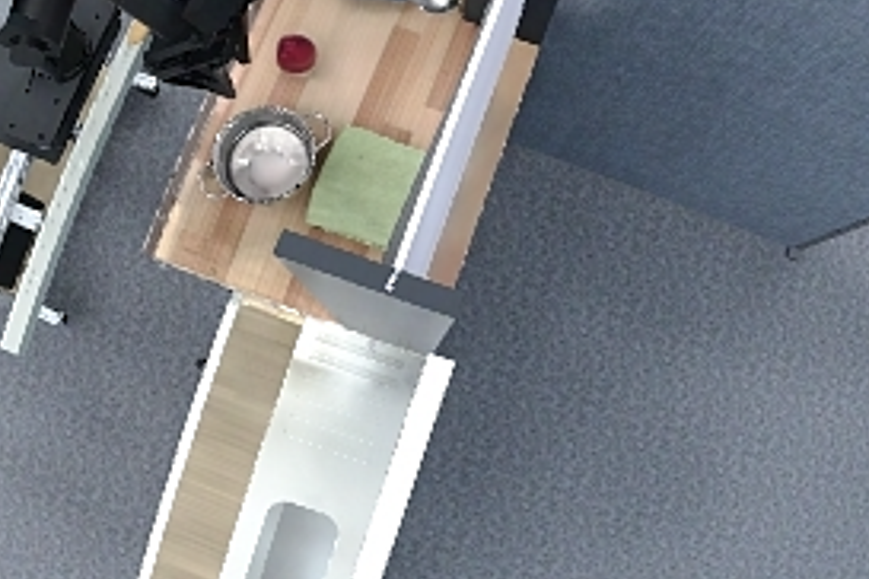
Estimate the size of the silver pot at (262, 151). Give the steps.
Physical size ~ 10.1 cm
Edges: (213, 148), (314, 162)
Size in pixels = sqrt((314 - 213)**2 + (162 - 148)**2) = 102 px
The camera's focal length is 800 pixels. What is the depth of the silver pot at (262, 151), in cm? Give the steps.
Depth = focal length * physical size / size in pixels = 800 * 10.1 / 102 = 79.2 cm
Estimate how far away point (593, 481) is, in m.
1.352
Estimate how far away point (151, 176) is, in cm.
133.7
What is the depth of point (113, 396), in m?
1.273
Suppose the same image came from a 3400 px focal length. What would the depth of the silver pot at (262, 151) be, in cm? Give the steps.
Depth = focal length * physical size / size in pixels = 3400 * 10.1 / 102 = 336.7 cm
